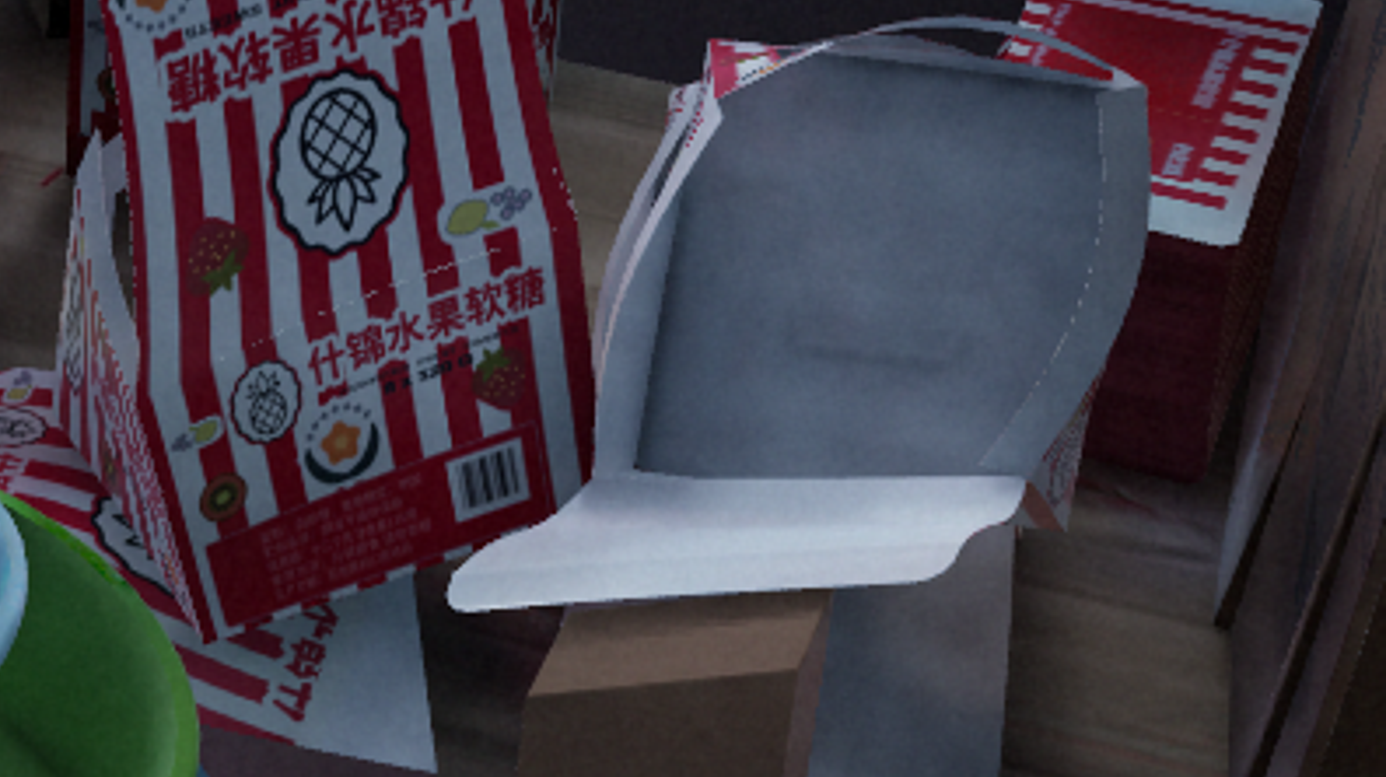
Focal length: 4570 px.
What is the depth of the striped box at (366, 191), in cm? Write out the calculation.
Real size: about 23.4 cm
Endpoints: (67, 255), (556, 152)
Size in the image = sqrt((556 - 67)^2 + (255 - 152)^2) = 500 px
Distance from the camera = focal length * real size / size in the image = 4570 * 23.4 / 500 = 213.9 cm
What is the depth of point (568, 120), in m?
2.591
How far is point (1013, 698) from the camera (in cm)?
219.1
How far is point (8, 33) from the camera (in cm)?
264.1
